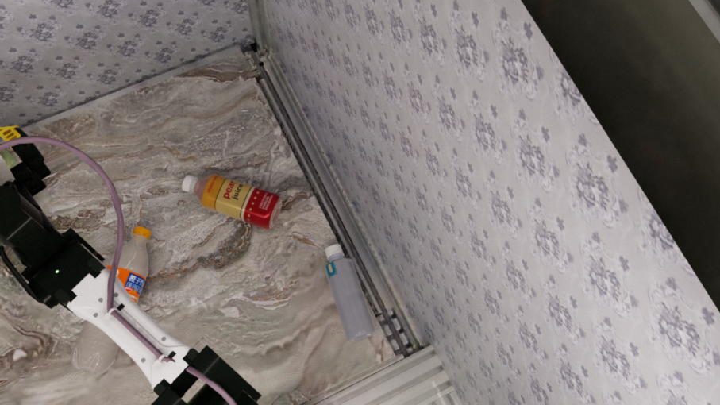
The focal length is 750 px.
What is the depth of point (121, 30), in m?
1.38
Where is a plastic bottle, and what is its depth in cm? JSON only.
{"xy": [346, 298], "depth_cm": 133.2}
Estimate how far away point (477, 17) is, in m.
0.62
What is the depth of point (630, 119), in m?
0.72
